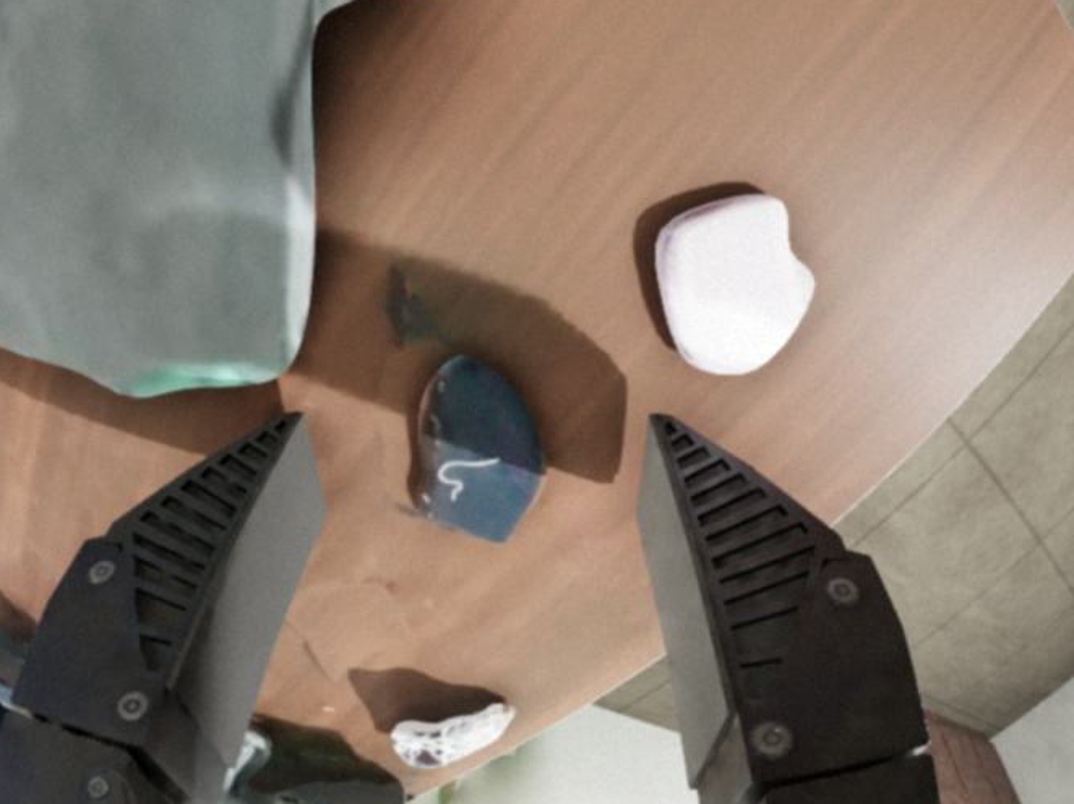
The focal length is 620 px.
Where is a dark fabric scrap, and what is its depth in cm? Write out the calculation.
Position in the image: (482, 409)
Endpoints: (418, 448), (543, 451)
Size in the image = sqrt((543 - 418)**2 + (451 - 448)**2) = 125 px
Real size ~ 2.6 cm
Distance = focal length * real size / size in the image = 620 * 2.6 / 125 = 12.9 cm
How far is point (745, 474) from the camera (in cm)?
10.2
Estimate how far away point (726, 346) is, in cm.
11.4
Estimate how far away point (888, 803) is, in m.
0.048
